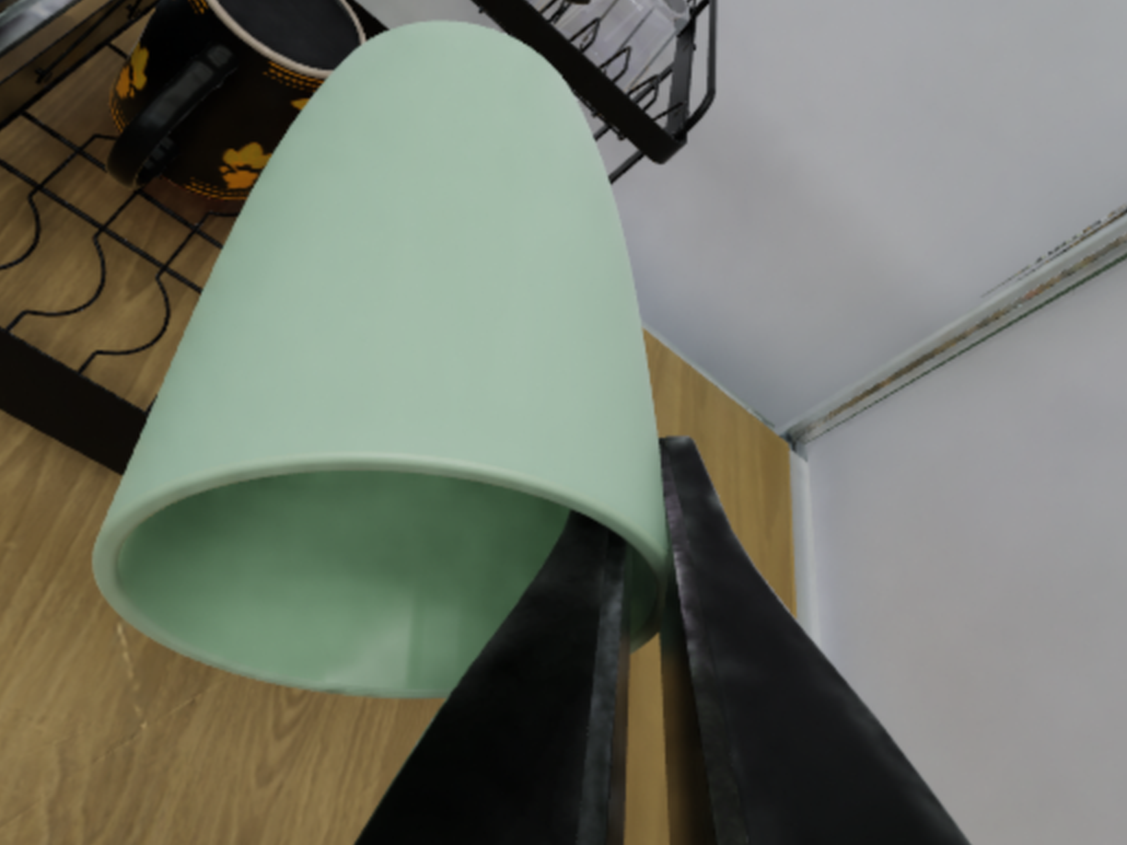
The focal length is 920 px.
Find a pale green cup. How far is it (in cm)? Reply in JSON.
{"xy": [307, 427], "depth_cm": 10.1}
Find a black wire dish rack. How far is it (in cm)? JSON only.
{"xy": [27, 392], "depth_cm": 39.9}
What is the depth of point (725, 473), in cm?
84.5
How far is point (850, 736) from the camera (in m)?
0.092
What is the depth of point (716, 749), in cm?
9.1
